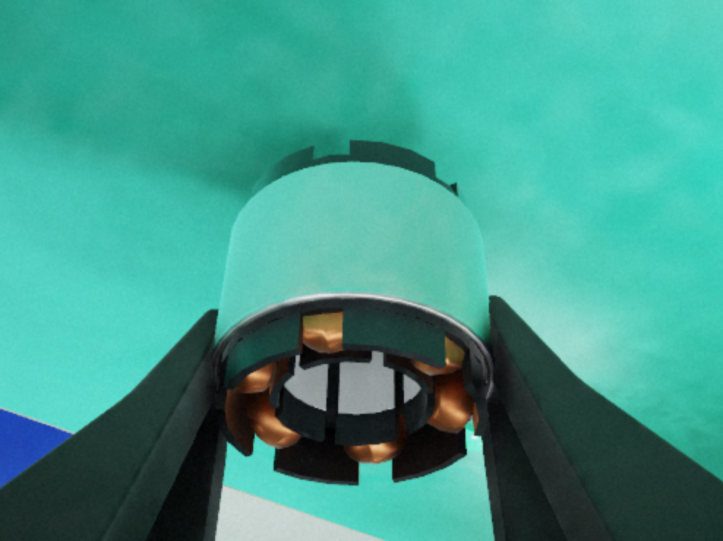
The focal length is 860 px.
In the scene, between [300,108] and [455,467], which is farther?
[455,467]

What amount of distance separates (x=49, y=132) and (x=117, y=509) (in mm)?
100

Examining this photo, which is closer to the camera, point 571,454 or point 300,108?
point 571,454

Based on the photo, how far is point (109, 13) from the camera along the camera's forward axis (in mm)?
147

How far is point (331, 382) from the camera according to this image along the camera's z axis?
0.149 m

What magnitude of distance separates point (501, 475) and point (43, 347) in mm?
137

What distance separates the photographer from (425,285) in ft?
0.400

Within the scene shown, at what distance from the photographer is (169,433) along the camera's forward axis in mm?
107

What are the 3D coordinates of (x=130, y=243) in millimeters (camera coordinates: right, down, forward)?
(-51, -6, 191)

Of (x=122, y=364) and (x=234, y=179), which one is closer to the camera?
(x=234, y=179)

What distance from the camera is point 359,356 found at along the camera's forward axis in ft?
0.402

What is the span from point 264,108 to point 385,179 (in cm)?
4.0

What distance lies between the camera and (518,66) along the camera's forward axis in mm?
156

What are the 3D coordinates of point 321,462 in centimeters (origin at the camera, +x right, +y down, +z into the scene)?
(-0.7, 3.2, 14.6)

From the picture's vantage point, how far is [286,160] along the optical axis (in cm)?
14.3

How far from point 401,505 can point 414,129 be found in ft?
0.540

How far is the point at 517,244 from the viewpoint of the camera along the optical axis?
0.631ft
